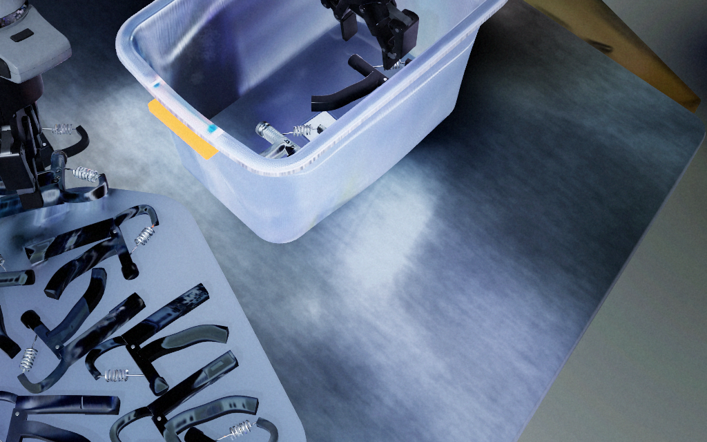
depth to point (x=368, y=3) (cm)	101.0
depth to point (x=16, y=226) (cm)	108.1
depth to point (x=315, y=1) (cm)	119.3
